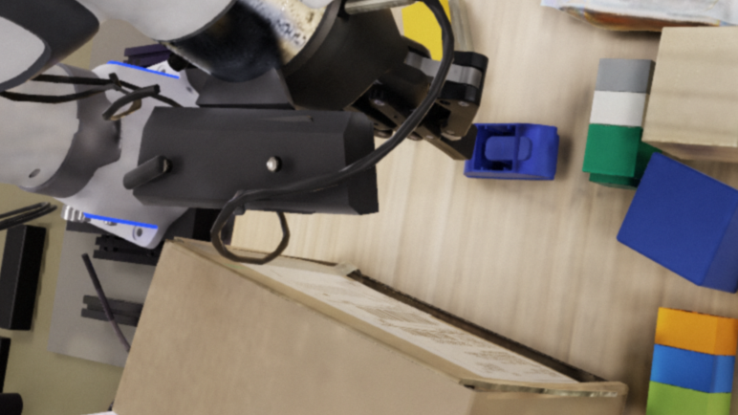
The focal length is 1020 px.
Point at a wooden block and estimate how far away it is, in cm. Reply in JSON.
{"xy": [728, 94], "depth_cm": 50.9}
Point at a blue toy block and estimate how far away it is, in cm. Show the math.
Location: (704, 250)
Edges: (672, 271), (714, 178)
Size in the image = √((714 - 672)² + (271 - 178)²) = 102 px
Physical size ≈ 5.1 cm
Distance = focal length × physical size / size in the image = 1020 × 5.1 / 102 = 51.0 cm
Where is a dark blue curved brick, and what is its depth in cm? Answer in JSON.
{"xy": [533, 145], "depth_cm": 61.0}
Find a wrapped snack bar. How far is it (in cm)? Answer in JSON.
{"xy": [616, 9], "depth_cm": 59.1}
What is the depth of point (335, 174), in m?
0.40
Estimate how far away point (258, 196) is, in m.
0.41
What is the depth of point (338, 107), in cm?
49.7
